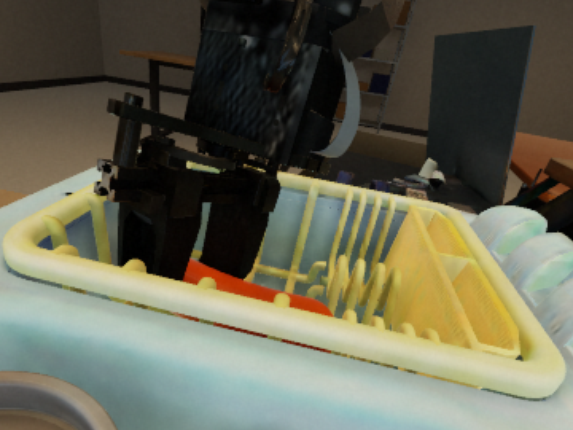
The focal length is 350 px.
[request] The surface at x=387, y=199 is how far from the surface at x=487, y=301?
a. 9 cm
b. 5 cm
[reply] a
[request] If I'm looking through this camera, how far away is the surface at x=131, y=193?
a. 10 cm
b. 18 cm
[reply] a
[request] Has the yellow dish rack seen at x=446, y=277 got more than 6 cm of space between it and the camera?
a. No
b. Yes
[reply] b
[request] please estimate depth for the surface at x=387, y=199
a. 20 cm
b. 6 cm
c. 11 cm
[reply] a
[request] Need depth of the surface at x=444, y=387 from the camera.
a. 9 cm
b. 6 cm
[reply] a
[request] between the surface at x=460, y=312 and the surface at x=66, y=333 which is further from camera
a. the surface at x=66, y=333
b. the surface at x=460, y=312
[reply] b
[request] As seen in the photo, which lies farther from the camera: the surface at x=487, y=301 or the surface at x=91, y=419?
a. the surface at x=91, y=419
b. the surface at x=487, y=301
[reply] b
